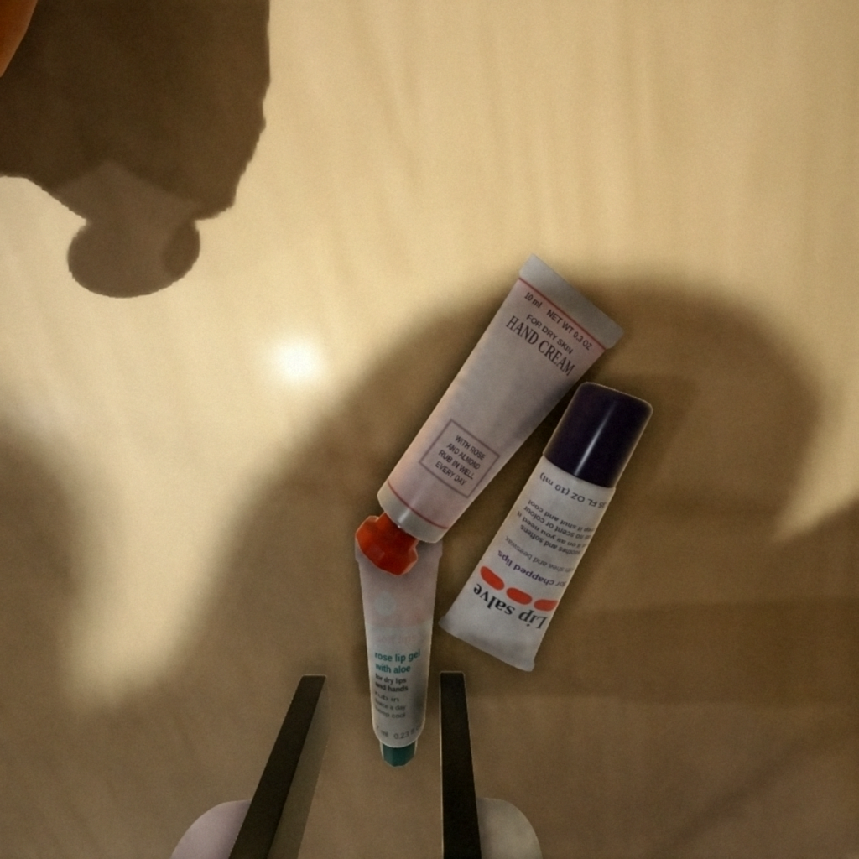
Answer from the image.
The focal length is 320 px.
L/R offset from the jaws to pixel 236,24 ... left 1.1 in
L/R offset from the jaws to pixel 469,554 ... right 1.0 in
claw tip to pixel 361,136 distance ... 6.0 in
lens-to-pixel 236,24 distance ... 2.8 in
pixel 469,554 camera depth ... 3.7 in
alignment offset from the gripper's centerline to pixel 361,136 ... left 0.1 in, up 5.9 in
